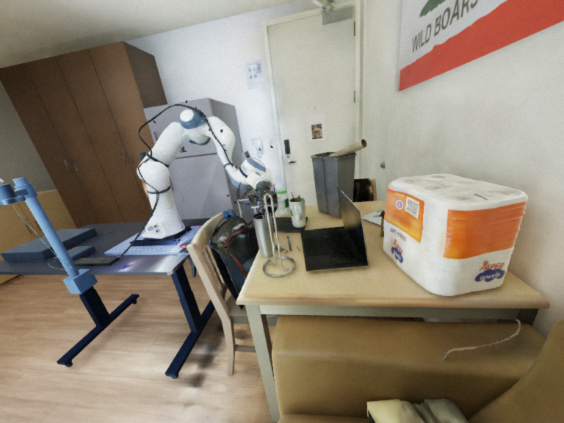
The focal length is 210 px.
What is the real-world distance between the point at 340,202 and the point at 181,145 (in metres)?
0.883

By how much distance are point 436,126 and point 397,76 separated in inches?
26.02

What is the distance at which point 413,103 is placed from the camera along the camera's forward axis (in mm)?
1231

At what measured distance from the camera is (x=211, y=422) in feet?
3.346

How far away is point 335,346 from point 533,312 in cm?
57.5

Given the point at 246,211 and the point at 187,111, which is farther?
the point at 246,211

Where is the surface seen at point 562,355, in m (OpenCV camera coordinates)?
(0.577, 0.296, 0.428)

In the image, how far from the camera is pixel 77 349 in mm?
1406

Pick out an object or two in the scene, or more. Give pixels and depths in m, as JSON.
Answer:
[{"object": "black laptop", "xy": [346, 244], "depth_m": 0.914}, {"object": "metal paper towel holder", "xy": [281, 275], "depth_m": 0.782}, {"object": "white mug", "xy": [294, 209], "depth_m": 1.100}]

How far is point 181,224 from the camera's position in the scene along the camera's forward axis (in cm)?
117.6

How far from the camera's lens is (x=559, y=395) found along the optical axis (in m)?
0.418

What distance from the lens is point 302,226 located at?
1.140 meters

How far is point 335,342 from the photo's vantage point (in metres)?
0.618

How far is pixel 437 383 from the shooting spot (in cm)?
55.1

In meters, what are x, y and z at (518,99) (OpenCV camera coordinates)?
(0.695, -0.328, 0.608)

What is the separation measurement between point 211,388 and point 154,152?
1319mm

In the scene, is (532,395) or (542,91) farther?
(542,91)

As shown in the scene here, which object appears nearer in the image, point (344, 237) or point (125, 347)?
point (344, 237)
